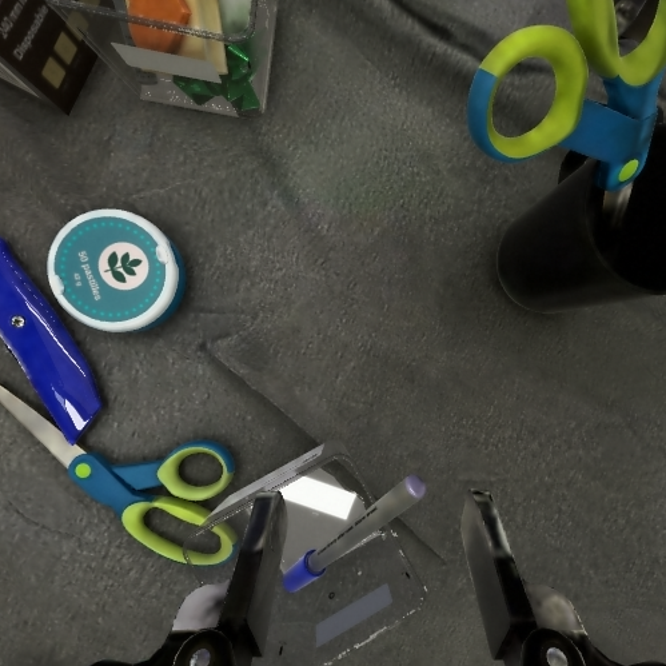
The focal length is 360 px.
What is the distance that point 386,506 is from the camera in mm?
160

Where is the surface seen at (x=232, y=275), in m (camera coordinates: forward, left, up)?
(0.268, 0.069, 0.038)

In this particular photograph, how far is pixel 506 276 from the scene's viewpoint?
247mm

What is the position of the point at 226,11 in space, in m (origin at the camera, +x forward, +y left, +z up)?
(0.235, 0.059, 0.183)

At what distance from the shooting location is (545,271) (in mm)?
205

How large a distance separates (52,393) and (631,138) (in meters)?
0.35

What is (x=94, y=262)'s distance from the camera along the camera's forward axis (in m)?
0.25

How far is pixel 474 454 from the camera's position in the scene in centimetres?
25.9

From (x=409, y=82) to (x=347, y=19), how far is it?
58 mm

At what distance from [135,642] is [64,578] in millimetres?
68

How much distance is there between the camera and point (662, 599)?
250mm

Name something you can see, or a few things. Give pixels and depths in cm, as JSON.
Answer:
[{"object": "pen", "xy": [375, 519], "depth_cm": 16.6}, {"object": "transparent container", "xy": [128, 39], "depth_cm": 21.2}]

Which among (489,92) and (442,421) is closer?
(489,92)

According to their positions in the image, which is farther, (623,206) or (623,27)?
(623,27)

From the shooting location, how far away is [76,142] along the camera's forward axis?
27.6 centimetres

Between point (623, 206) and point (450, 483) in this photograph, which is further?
point (450, 483)

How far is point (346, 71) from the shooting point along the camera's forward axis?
0.922ft

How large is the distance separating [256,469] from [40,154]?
0.838 feet
